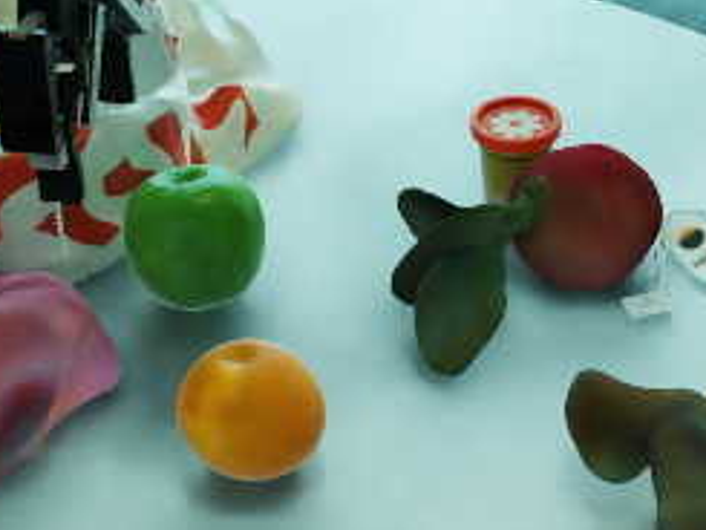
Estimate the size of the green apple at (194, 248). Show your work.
Physical size ≈ 8.2 cm
Edges: (194, 164), (194, 311)
Size in pixels = 311 - 164 = 147 px
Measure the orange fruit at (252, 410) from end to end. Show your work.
Physical size ≈ 7.0 cm
Edges: (199, 357), (302, 460)
Size in pixels = √((302 - 199)² + (460 - 357)²) = 146 px
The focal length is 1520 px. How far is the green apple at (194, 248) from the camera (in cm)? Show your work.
Distance from the camera = focal length × physical size / size in pixels = 1520 × 8.2 / 147 = 84.8 cm
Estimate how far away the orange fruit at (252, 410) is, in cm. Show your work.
Distance from the camera = focal length × physical size / size in pixels = 1520 × 7.0 / 146 = 72.9 cm
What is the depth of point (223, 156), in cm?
95.4
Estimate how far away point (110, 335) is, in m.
0.856
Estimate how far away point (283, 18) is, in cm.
111.3
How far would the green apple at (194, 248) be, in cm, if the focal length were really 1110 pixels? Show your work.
Distance from the camera = focal length × physical size / size in pixels = 1110 × 8.2 / 147 = 61.9 cm
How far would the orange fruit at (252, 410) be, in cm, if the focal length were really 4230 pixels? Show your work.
Distance from the camera = focal length × physical size / size in pixels = 4230 × 7.0 / 146 = 202.8 cm
